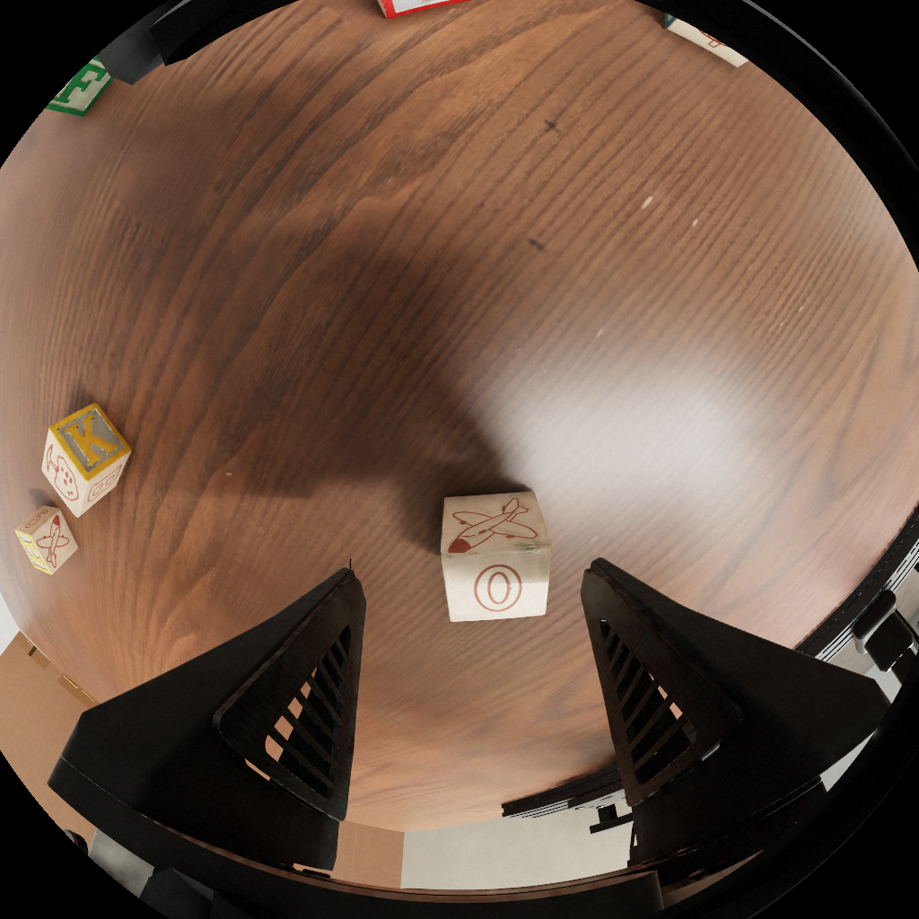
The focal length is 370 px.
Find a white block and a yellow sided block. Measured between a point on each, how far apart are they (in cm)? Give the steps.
White block: at (482, 580), depth ≈ 10.1 cm
Yellow sided block: at (43, 534), depth ≈ 11.6 cm
Difference in the image plane ≈ 24.8 cm
Depth difference = 11.6 − 10.1 = 1.5 cm
Total distance = √(difference in the image plane² + depth difference²) = √(24.8² + 1.5²) = 24.8 cm
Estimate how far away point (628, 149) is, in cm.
7.4
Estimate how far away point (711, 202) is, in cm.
7.9
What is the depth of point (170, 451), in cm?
11.6
